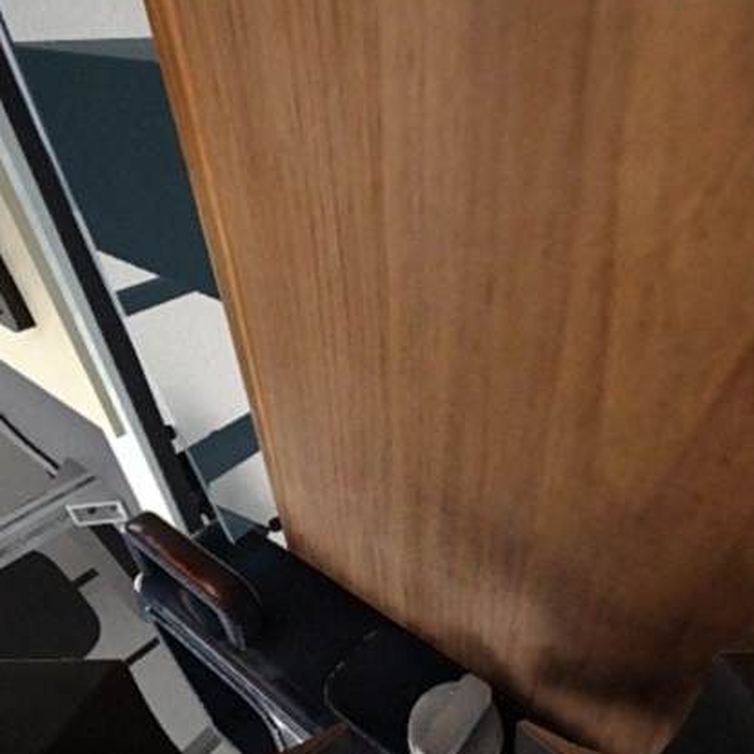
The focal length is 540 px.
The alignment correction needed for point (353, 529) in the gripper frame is 26mm to the left and 35mm up.
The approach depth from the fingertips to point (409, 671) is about 28mm.
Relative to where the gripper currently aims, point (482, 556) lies 13mm to the right and 47mm up.
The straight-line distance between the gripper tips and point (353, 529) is 65mm.
